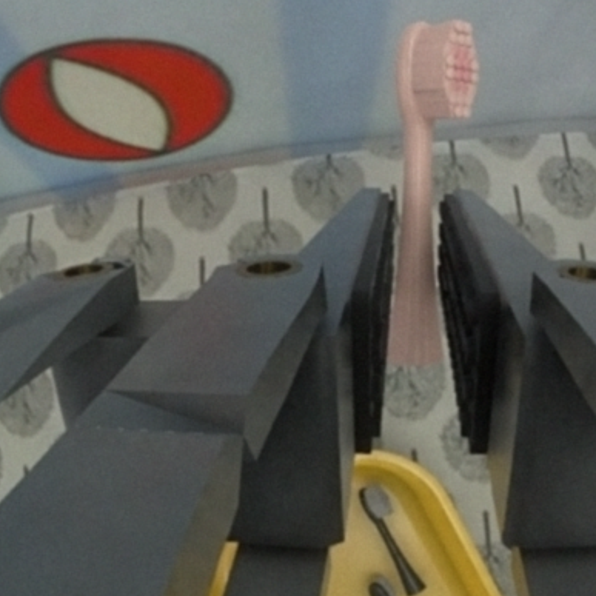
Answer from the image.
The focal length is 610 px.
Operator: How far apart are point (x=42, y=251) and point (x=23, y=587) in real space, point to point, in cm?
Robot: 44cm.
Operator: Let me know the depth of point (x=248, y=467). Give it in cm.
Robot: 5cm.
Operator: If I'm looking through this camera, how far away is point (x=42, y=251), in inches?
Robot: 16in.
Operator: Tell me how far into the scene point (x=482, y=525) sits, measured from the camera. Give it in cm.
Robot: 35cm.
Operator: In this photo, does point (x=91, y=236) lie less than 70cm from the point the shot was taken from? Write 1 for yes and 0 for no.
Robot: 1
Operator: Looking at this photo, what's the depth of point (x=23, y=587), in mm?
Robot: 18mm.
